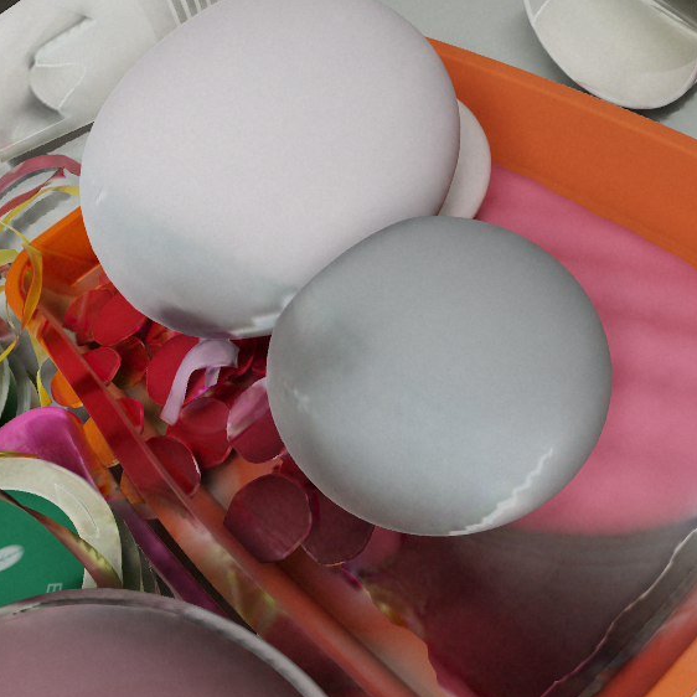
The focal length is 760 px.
Could you check which is nearer to the camera, point column 407, row 511 or the orange tray seen at column 309, row 602? -> point column 407, row 511
What depth would a depth sensor at the camera report for point column 60, row 443? -> 21.1 cm
Tell me how far it is between the orange tray seen at column 309, row 602 and point column 407, row 511. -> 5.0 cm
Give me the range from the camera to point column 319, row 432. -> 14.5 cm
Point column 617, row 574 is further than point column 413, row 454 by how much? -> 3.4 cm
